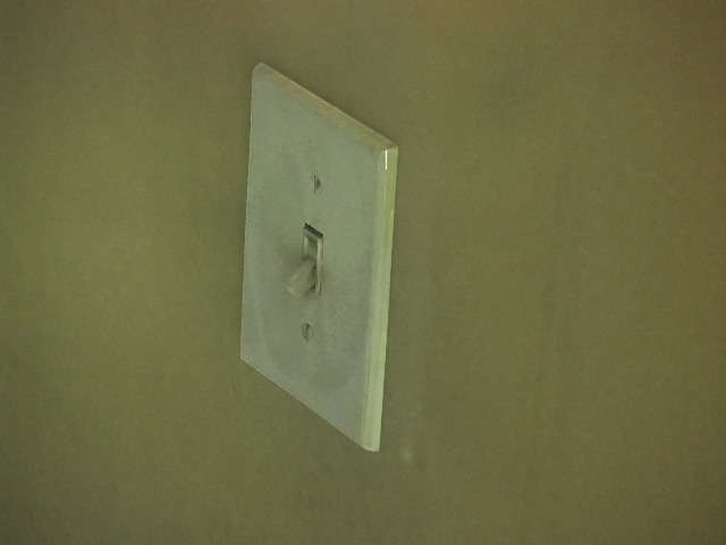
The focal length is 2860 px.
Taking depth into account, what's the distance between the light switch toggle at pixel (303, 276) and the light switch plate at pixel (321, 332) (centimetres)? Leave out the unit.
2.4

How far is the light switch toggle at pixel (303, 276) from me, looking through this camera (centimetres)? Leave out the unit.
103.7

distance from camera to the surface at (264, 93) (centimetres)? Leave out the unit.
103.3

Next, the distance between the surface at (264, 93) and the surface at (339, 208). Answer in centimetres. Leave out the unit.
5.2

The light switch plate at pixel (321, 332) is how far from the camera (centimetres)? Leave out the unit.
104.7

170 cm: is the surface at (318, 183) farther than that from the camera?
No

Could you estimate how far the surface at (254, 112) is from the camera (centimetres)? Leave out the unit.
104.1

